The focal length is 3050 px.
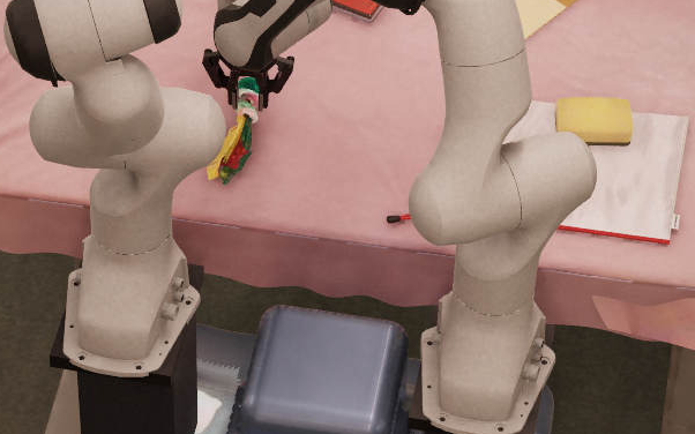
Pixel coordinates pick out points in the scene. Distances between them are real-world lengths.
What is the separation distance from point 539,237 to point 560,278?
0.379 metres

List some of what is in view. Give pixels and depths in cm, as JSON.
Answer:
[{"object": "yellow sponge", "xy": [615, 125], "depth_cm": 448.2}]

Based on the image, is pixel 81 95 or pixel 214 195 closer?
pixel 81 95

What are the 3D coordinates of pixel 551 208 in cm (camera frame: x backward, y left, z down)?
(-395.1, -26.4, -1.1)

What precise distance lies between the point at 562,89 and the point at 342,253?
1.476 ft

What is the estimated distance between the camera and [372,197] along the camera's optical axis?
14.518ft

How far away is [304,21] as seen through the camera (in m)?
4.213

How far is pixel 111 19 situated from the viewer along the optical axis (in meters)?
3.674

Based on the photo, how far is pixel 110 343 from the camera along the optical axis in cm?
416.0

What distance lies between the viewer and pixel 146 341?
4.161m

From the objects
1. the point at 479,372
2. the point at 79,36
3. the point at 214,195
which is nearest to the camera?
the point at 79,36

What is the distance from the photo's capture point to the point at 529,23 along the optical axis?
4666 mm

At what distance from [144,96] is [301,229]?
68.5 centimetres

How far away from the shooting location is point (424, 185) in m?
3.915

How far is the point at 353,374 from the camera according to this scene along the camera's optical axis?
4169 mm

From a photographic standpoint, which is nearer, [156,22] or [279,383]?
[156,22]

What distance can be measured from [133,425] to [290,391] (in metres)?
0.341

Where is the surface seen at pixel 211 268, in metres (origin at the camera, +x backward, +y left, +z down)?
(-4.486, 0.199, 0.075)
